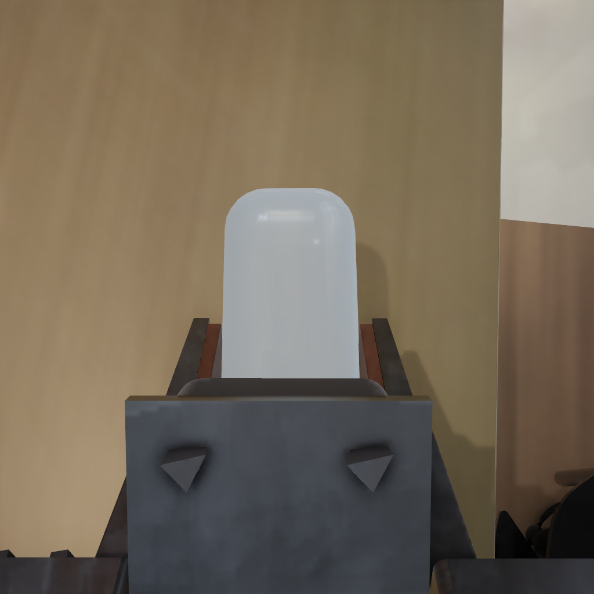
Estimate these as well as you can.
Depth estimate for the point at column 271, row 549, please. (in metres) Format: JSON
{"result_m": 0.061}
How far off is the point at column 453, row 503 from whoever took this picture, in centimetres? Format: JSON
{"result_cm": 10.6}
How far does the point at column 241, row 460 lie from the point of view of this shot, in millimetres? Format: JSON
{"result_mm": 60}
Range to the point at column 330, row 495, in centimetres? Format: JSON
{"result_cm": 6.1}
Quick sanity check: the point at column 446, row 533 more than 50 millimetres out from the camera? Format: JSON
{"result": true}
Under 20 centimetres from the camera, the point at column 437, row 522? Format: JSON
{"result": true}
